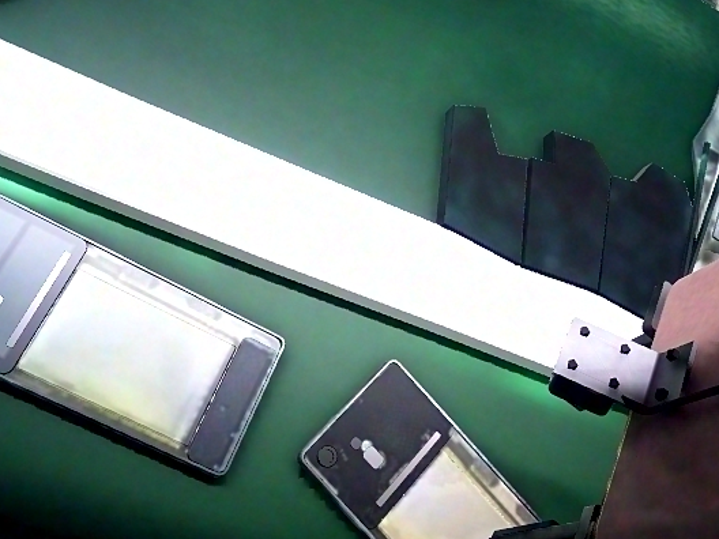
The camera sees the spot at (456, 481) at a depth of 44 centimeters.
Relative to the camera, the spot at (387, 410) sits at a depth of 44 centimeters.
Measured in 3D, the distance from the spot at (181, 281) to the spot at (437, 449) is 16 centimeters.
